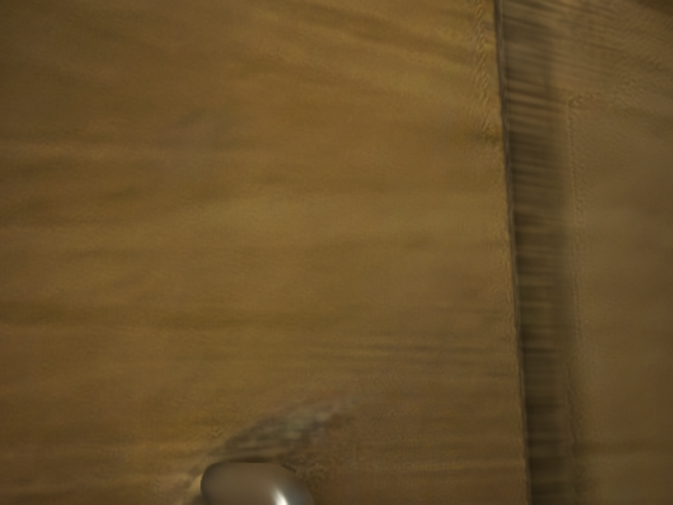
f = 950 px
farther from camera: the surface at (377, 103) or the surface at (65, 75)? -> The surface at (377, 103) is the farther one.
depth of the surface at (466, 498)
Answer in mm. -> 199 mm from the camera.
distance the surface at (466, 473) and the surface at (314, 355)
Answer in mm. -> The distance is about 44 mm.
Depth of the surface at (525, 411) minus depth of the surface at (314, 355), in mm? -> Approximately 34 mm.
the depth at the surface at (440, 13), in mm? -> Somewhere near 219 mm.
Distance of the surface at (525, 411) relative to the surface at (65, 75), in mm? -> The distance is about 125 mm.
